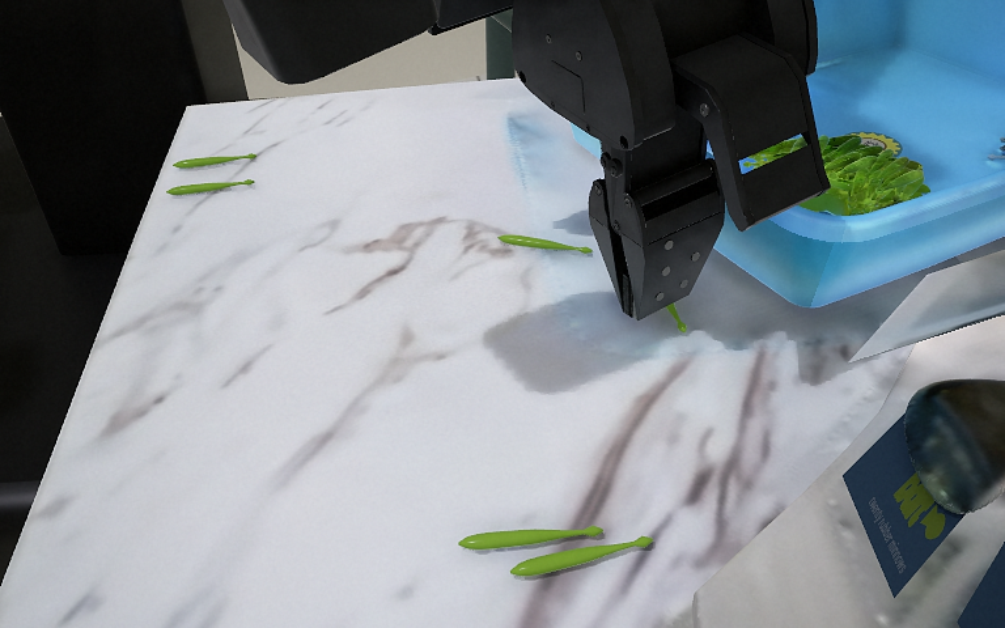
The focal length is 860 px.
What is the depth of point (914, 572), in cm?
23.9
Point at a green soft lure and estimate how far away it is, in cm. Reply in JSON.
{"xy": [516, 241], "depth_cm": 40.5}
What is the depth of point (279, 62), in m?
0.21
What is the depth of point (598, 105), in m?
0.27
